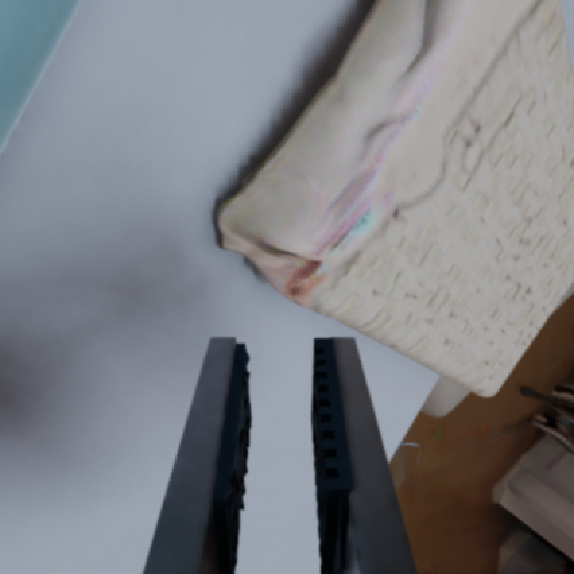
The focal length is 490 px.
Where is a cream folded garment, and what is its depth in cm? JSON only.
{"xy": [422, 232], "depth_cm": 18.6}
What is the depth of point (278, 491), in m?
0.26
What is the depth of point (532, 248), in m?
0.25
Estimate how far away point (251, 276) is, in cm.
18.5
